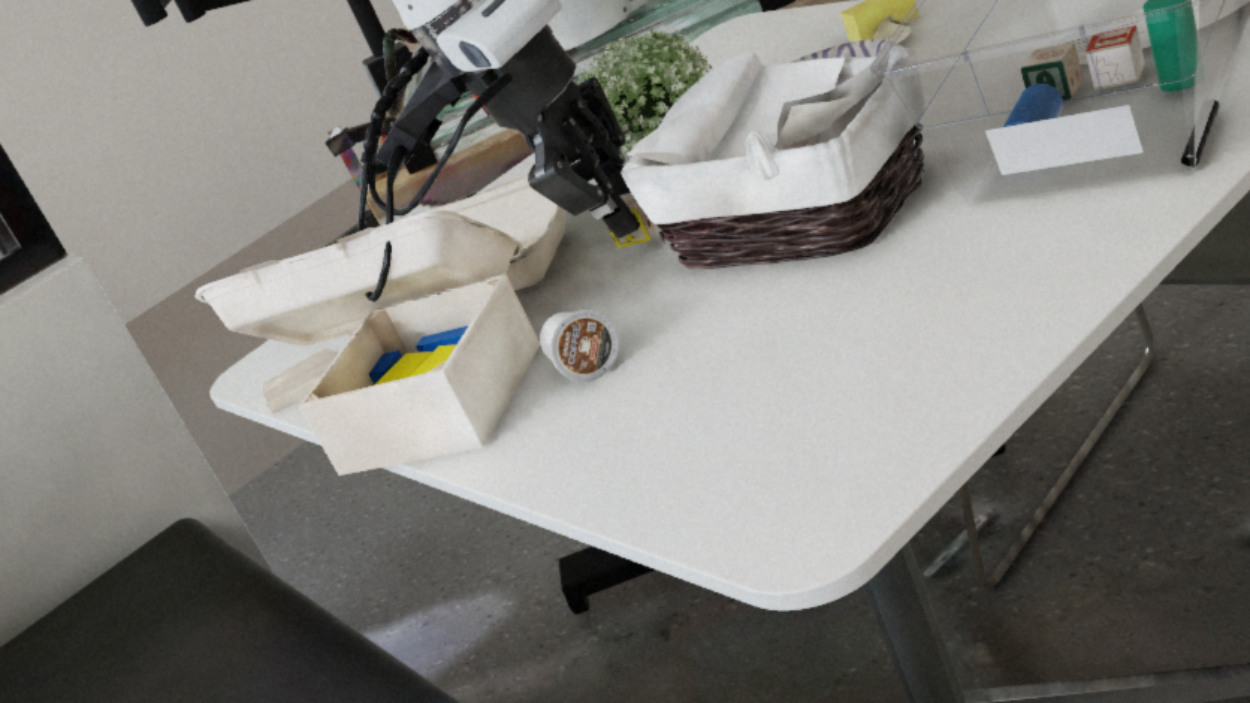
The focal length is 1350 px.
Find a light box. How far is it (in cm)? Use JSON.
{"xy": [377, 440], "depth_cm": 94.2}
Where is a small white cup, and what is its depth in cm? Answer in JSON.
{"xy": [564, 340], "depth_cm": 91.8}
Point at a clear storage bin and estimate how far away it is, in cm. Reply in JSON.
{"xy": [1066, 93], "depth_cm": 81.5}
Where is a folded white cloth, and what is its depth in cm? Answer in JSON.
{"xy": [703, 100], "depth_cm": 100.7}
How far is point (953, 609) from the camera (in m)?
1.660
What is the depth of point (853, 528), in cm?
67.4
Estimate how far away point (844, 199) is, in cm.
89.3
